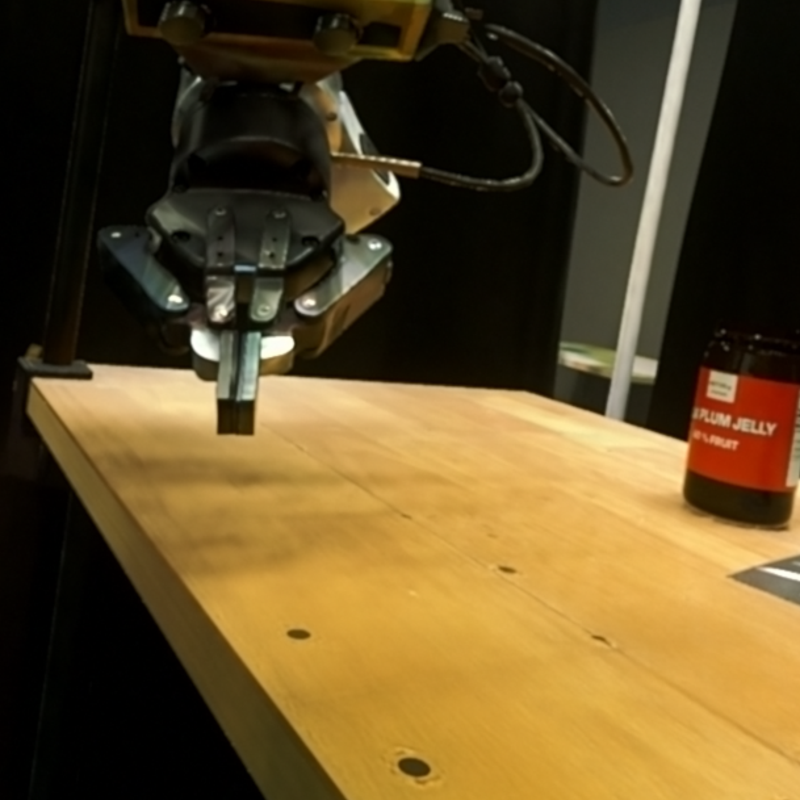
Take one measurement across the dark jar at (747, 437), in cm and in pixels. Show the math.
True size ≈ 12.8 cm
Edge pixels: (734, 521), (765, 326)
Size in the image = √((765 − 734)² + (521 − 326)²) = 197 px
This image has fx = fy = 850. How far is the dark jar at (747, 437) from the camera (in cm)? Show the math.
Distance from the camera = focal length × true size ÷ size in the image = 850 × 12.8 ÷ 197 = 55.2 cm
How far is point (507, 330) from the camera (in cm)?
114.5
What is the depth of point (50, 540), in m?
0.836
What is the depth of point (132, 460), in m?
0.491
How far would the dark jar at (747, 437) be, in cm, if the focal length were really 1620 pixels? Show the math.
Distance from the camera = focal length × true size ÷ size in the image = 1620 × 12.8 ÷ 197 = 105.3 cm
